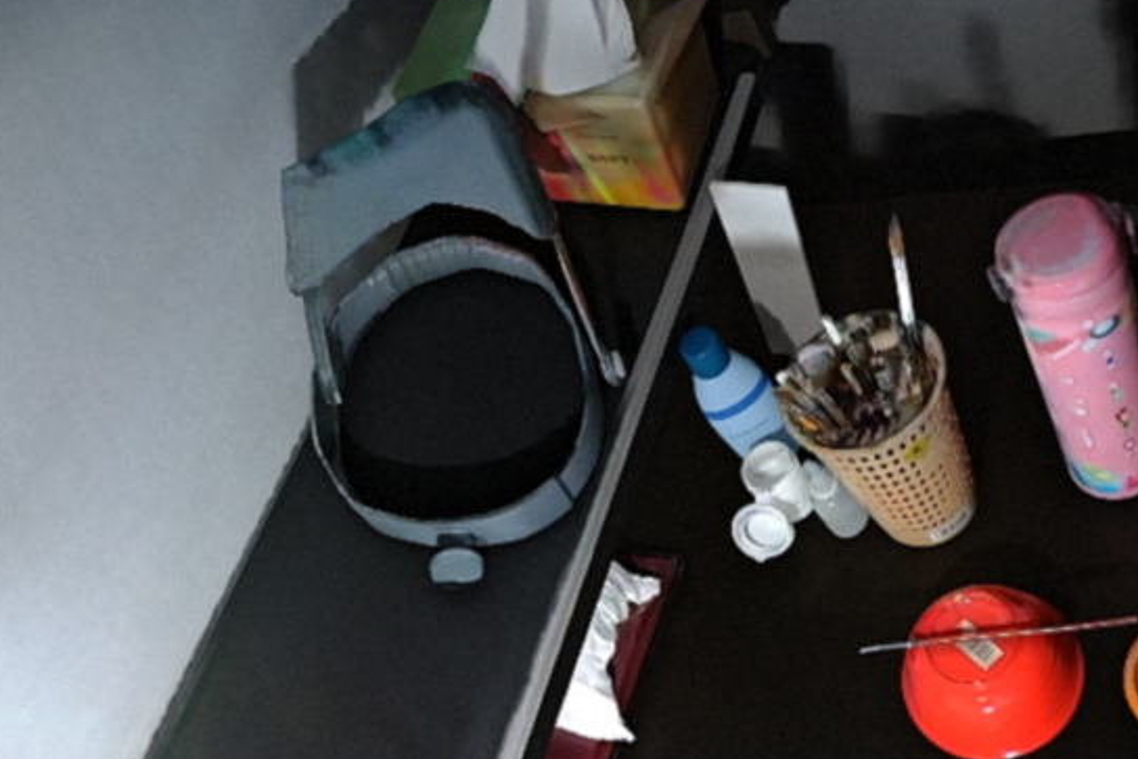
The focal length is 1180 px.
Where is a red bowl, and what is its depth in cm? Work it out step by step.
Location: (990, 716)
Edges: (908, 708), (1081, 691)
Size in pixels = √((1081 − 908)² + (708 − 691)²) = 174 px
Physical size ≈ 10.5 cm
Depth = focal length × physical size ÷ size in pixels = 1180 × 10.5 ÷ 174 = 71.2 cm
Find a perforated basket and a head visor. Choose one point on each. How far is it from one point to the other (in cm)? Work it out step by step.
Perforated basket: pixel (913, 456), depth ≈ 70.1 cm
Head visor: pixel (446, 164), depth ≈ 69.1 cm
Difference in the image plane ≈ 32.5 cm
Depth difference = 70.1 − 69.1 = 1.0 cm
Total distance = √(difference in the image plane² + depth difference²) = √(32.5² + 1.0²) = 32.5 cm
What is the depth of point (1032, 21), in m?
0.92
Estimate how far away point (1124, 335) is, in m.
0.64
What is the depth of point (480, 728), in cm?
64.4
